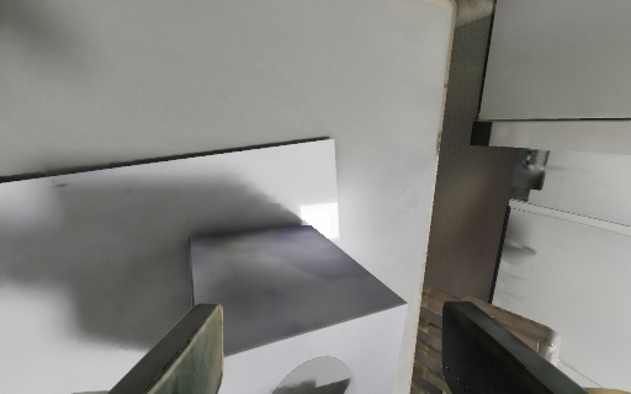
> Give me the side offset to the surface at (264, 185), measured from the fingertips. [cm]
left by 4.9 centimeters
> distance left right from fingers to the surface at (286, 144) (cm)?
left by 3.0 centimeters
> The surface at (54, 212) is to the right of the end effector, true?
no
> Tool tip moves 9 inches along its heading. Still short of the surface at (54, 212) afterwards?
no
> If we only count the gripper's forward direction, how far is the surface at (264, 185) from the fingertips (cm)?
roughly 15.2 centimeters
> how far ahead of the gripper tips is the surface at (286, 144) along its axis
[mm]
roughly 160 millimeters
